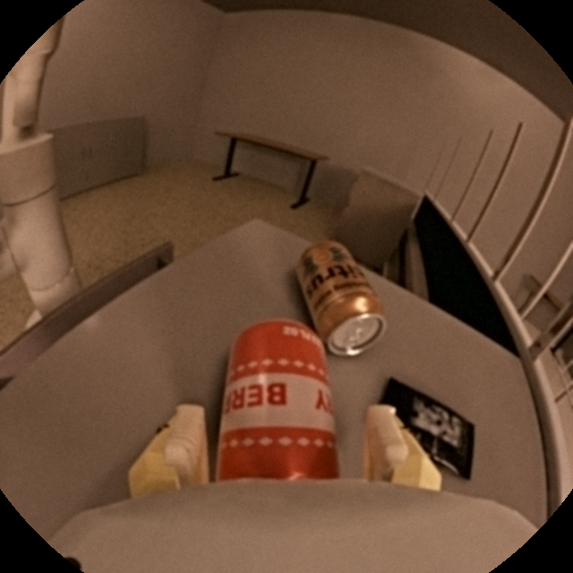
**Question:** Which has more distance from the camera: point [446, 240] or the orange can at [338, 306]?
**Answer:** point [446, 240]

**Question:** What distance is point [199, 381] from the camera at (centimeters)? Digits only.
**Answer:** 16.4

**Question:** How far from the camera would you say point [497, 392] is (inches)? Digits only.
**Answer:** 8.7

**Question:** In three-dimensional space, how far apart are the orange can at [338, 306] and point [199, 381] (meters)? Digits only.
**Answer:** 0.125

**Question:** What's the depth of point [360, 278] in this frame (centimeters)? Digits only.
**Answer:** 21.4

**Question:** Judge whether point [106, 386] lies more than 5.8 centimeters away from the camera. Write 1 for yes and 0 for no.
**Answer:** 1

